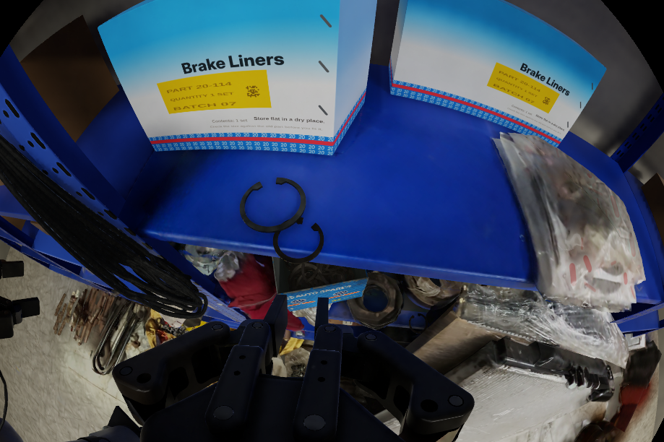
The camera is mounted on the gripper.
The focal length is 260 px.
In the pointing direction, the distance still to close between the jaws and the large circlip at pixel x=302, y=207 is 3.9 inches.
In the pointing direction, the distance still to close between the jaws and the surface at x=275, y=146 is 5.8 inches.
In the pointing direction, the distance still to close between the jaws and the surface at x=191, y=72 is 3.0 inches.
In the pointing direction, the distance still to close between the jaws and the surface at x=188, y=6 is 0.9 inches.
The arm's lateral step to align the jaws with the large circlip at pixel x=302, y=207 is 0.4 inches left.
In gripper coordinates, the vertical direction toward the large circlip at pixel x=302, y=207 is up.
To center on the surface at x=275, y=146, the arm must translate left.
